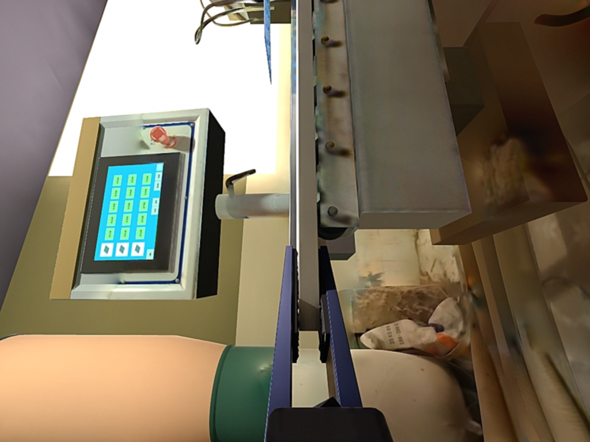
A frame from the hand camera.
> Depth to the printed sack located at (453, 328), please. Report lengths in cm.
Roughly 135.3 cm.
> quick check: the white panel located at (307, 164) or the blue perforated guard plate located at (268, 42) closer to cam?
The white panel.
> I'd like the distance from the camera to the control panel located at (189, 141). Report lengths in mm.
Roughly 594 mm.
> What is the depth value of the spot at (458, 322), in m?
Roughly 1.354 m.
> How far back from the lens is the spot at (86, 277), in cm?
Roughly 55.1 cm.
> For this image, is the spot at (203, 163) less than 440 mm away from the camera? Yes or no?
No.
